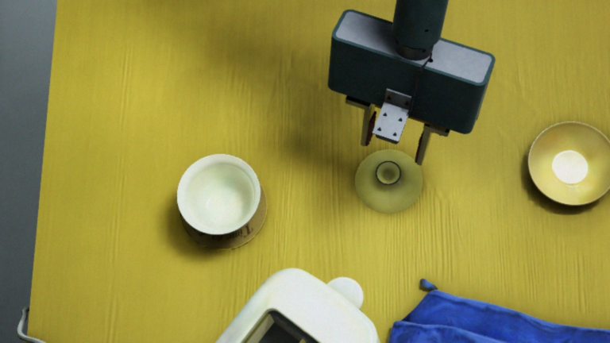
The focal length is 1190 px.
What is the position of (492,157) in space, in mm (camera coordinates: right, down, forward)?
(208, -15, 1321)

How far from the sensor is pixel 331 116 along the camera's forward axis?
135.2 cm

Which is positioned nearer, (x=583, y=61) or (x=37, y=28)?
(x=583, y=61)

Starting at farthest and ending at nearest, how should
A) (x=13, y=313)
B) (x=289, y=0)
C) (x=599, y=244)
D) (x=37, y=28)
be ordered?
1. (x=37, y=28)
2. (x=13, y=313)
3. (x=289, y=0)
4. (x=599, y=244)

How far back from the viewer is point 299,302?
1.121 metres

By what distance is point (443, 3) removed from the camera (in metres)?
1.071

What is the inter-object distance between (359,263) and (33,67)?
3.686 ft

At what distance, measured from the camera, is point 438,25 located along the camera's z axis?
1093mm

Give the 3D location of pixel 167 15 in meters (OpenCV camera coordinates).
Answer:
(-0.162, -0.184, 1.408)

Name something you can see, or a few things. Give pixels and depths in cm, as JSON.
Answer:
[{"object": "white power cord", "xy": [21, 323], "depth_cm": 132.3}, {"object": "teacup lid", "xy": [384, 172], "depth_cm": 130.2}, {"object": "yellow dish", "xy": [570, 174], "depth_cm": 130.3}]

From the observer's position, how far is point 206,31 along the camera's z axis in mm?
1398

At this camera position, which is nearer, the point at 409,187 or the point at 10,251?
the point at 409,187

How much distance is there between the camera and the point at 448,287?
128.0 centimetres

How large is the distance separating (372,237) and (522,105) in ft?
0.743

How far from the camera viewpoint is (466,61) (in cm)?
113.0

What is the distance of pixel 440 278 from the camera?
1284 mm

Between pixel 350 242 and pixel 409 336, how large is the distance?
0.430ft

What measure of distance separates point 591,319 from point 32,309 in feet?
1.976
